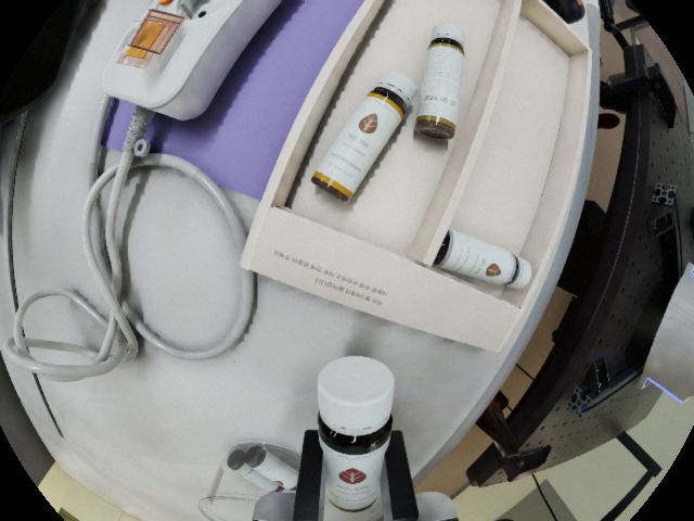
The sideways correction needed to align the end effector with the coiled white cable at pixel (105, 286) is 165 millimeters to the left.
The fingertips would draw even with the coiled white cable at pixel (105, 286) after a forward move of 55 millimeters.
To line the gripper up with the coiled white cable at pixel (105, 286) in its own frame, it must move 40 millimeters up.
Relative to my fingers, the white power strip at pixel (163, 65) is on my left.
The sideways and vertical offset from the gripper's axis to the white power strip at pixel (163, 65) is 99 millimeters to the left and 165 millimeters up.
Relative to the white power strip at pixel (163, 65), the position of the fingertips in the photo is lower.
